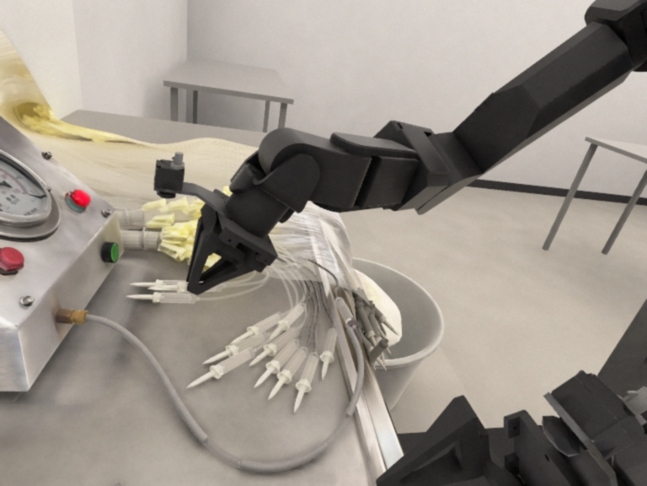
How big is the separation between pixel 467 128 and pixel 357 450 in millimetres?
498

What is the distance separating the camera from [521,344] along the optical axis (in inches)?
74.39

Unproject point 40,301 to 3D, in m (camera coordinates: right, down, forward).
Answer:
(-0.246, 0.051, 0.356)

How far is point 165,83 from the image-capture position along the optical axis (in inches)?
73.63

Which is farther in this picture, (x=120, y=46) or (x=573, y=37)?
(x=120, y=46)

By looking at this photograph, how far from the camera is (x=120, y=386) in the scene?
1.255 ft

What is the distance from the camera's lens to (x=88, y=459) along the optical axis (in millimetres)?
319

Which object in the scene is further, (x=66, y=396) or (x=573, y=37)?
(x=573, y=37)

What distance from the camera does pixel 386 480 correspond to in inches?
10.32

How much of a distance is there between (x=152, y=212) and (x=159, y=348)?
28.6 centimetres

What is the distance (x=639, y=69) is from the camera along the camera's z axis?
0.570m

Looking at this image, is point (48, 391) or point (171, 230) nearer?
point (48, 391)

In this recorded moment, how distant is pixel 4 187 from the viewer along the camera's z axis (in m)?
0.403

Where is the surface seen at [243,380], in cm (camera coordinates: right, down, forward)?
(-8.1, 13.8, 41.3)

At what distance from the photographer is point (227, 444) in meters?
0.349

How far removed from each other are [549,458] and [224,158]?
841mm

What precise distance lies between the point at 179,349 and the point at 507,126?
53.3 cm
